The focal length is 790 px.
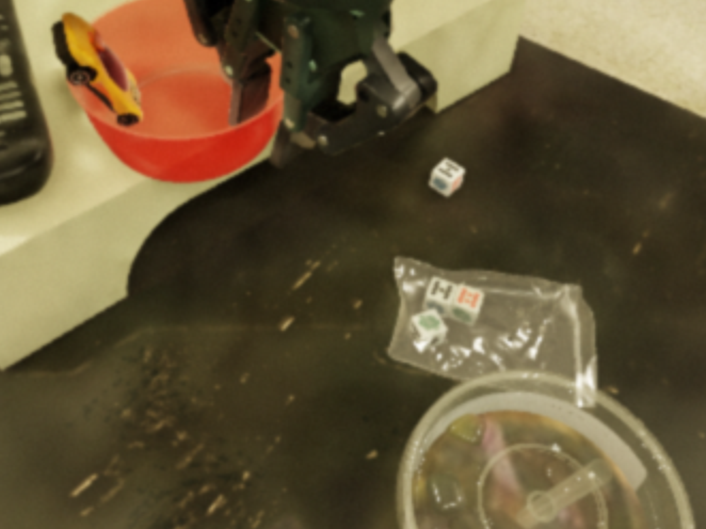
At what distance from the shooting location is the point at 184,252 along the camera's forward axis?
0.49m

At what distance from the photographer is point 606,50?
4.070 ft

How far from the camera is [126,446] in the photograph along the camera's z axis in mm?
420

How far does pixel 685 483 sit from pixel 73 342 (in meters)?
0.34

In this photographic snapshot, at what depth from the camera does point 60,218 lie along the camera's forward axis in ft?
1.29

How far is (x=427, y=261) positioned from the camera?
50.1 centimetres

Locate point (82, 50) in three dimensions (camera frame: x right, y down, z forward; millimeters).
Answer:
(-130, -103, 369)

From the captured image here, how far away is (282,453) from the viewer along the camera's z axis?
0.42 m

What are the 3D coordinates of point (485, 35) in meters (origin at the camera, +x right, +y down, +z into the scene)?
(0.094, -0.163, 0.553)

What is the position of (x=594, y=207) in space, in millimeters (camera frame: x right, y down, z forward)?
(161, -39, 536)

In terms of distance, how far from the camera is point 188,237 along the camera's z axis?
0.50 m

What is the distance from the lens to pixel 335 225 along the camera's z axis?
1.685ft

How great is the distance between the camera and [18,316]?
417mm

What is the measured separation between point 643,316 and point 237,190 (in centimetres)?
26.6

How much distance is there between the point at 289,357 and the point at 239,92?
0.16m
